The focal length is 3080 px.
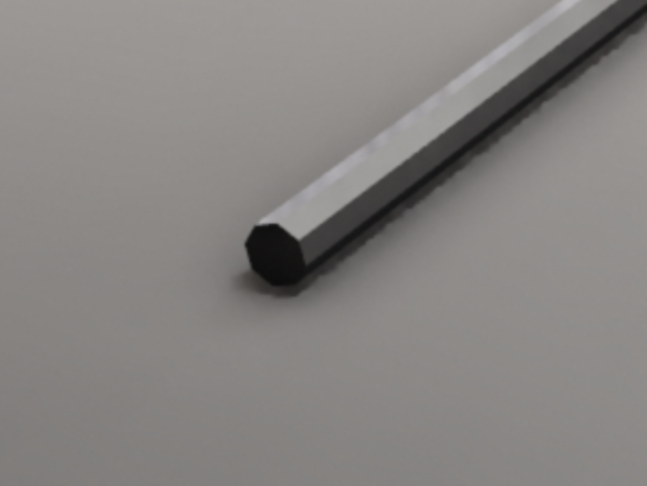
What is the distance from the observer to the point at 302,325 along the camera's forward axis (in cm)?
27.0

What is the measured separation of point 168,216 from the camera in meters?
0.289

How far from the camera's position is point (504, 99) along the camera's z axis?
11.86 inches

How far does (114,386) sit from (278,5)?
0.279 ft

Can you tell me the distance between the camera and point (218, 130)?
1.004 ft

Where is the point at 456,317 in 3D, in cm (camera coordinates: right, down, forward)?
(1.2, 0.7, 27.1)

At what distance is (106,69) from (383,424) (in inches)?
3.05

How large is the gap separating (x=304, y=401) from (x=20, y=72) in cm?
7.4

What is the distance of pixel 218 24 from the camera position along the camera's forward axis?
330mm

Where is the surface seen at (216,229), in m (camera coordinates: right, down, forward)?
(-0.010, -0.001, 0.286)

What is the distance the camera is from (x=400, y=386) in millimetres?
260

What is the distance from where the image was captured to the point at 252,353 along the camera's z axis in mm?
265

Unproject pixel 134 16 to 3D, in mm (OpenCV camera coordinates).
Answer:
(-20, -24, 332)

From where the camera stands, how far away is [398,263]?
0.920 feet

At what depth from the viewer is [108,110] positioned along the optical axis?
0.310 metres
